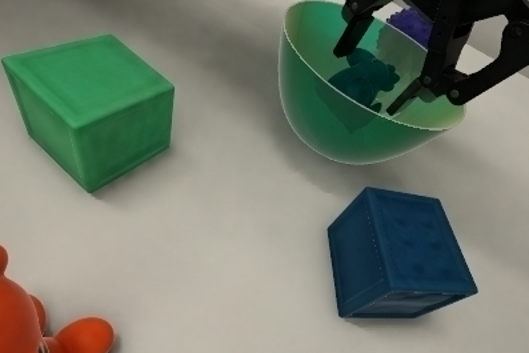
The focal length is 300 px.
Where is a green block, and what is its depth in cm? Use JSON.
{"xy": [121, 121], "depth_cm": 15.0}
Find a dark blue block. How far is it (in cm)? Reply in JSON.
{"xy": [424, 268], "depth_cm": 14.9}
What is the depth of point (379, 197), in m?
0.169
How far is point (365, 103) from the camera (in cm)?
24.7
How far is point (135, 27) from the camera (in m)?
0.273
